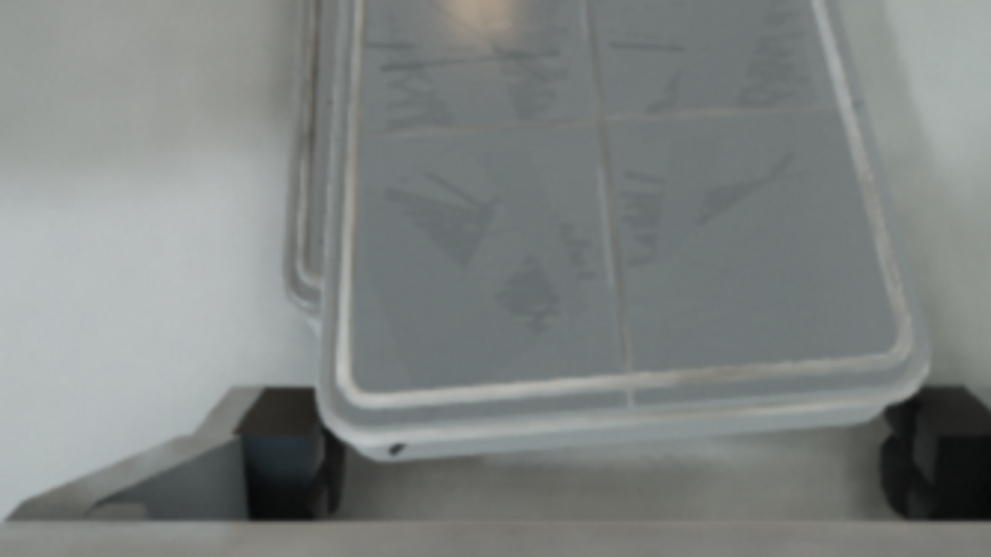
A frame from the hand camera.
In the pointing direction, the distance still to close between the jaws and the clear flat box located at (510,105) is 0.9 centimetres.
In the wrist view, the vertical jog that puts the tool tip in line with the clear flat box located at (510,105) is 4.6 centimetres up.
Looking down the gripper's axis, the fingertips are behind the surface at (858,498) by 0.5 centimetres.
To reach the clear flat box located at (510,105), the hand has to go left.
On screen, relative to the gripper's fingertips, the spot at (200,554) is lower.
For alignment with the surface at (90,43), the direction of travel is left.
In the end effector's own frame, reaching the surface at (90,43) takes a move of 10.3 centimetres left, 5.1 centimetres up and 6.7 centimetres forward.
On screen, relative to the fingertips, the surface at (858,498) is lower.
